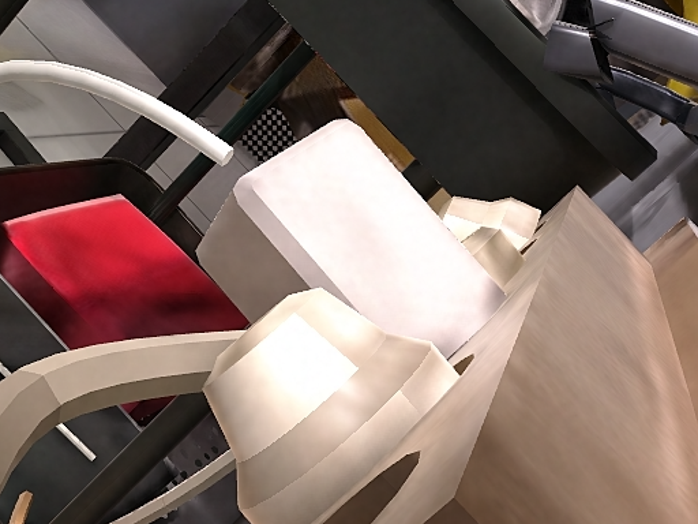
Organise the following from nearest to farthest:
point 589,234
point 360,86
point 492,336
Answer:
point 492,336, point 589,234, point 360,86

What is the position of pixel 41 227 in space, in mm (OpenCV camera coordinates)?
(-186, -21, 635)

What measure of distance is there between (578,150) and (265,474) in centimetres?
24.4

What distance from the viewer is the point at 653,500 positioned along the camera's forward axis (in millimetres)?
116

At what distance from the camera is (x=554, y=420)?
0.356 ft

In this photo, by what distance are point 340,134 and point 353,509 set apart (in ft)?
0.280

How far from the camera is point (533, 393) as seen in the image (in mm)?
110

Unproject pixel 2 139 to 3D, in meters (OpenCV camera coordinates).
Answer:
(-0.501, -0.176, 1.525)

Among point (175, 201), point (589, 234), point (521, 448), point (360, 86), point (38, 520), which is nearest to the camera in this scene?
point (521, 448)

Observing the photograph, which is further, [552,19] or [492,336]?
[552,19]

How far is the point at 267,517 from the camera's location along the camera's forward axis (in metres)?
0.136

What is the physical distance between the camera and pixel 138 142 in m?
1.149

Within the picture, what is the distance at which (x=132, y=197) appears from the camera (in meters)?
0.787

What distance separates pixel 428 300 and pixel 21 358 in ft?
1.371

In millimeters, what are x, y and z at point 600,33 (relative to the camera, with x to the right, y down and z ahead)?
(81, -74, 336)

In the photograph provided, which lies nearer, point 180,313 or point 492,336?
point 492,336

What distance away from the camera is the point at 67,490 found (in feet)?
1.651

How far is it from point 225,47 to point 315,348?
1.013 metres

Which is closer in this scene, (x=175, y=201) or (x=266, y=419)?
(x=266, y=419)

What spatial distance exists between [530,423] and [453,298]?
8.2 cm

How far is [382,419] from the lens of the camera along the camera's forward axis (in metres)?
0.131

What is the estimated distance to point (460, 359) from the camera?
158 mm

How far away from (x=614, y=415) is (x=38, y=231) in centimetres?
54.4
